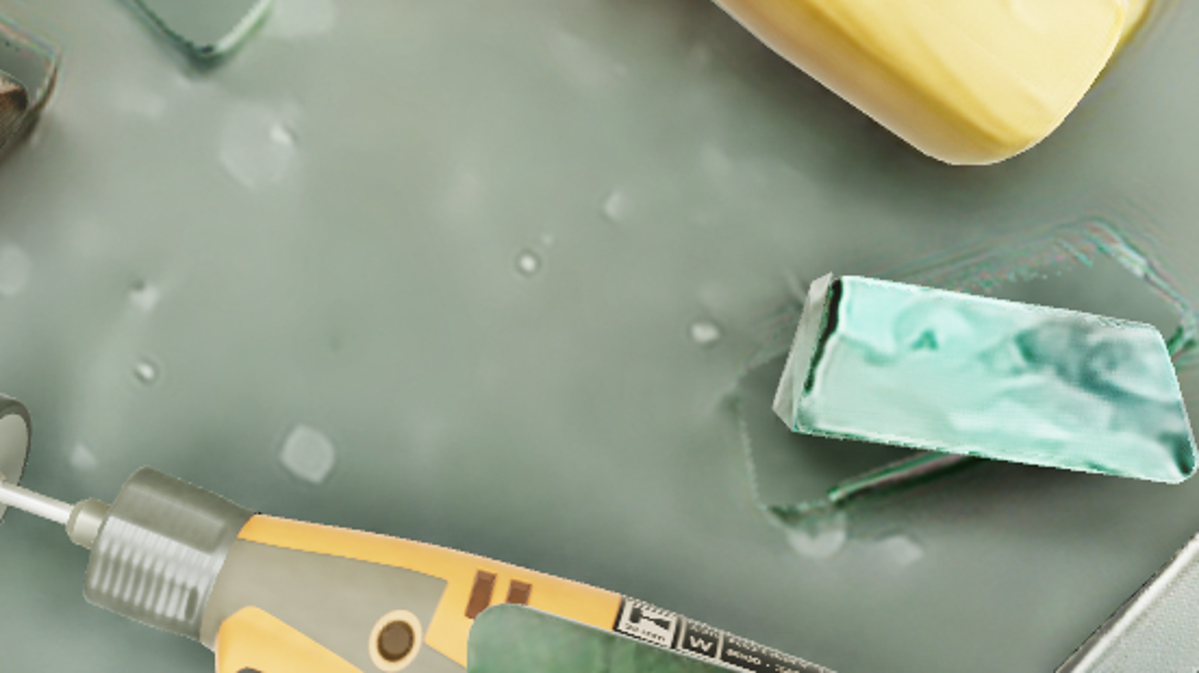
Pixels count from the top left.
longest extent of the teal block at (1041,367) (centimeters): 6.1
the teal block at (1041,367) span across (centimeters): 2.4
